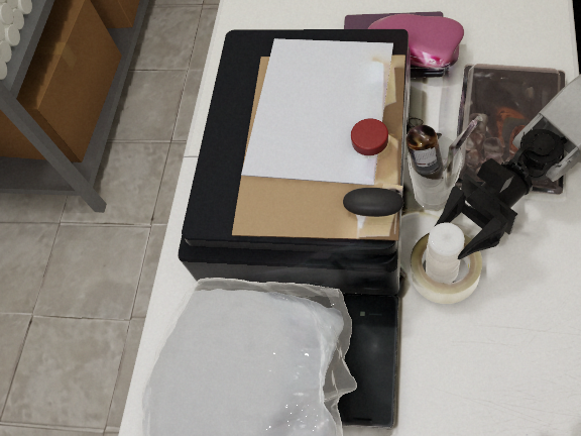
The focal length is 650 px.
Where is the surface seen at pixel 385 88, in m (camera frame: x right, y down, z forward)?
(0.157, -0.213, 1.057)

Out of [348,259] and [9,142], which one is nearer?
[348,259]

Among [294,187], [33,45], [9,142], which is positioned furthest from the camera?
[9,142]

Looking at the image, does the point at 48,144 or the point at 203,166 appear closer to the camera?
the point at 203,166

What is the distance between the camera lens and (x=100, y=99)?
2.17 meters

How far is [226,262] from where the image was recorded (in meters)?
1.02

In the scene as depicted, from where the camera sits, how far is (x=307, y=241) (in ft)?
3.15

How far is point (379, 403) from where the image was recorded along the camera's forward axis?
96.3 centimetres

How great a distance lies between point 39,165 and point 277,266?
1.38 m

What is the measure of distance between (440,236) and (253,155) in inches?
12.59

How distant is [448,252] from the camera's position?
3.084ft

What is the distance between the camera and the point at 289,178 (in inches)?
39.64

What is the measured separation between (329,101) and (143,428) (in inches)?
23.10

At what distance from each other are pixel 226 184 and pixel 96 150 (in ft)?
3.96

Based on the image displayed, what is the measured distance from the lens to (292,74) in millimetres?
1102

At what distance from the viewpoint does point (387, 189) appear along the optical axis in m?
0.95

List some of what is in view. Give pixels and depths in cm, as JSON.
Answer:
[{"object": "clear packing tape roll", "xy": [437, 293], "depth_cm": 100.2}, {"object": "large black box", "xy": [323, 268], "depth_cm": 99.1}, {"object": "short red cylinder", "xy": [375, 142], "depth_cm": 98.7}, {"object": "brown envelope", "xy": [258, 206], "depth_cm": 99.6}]

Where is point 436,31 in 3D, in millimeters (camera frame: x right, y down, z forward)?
(273, -349, 1201)
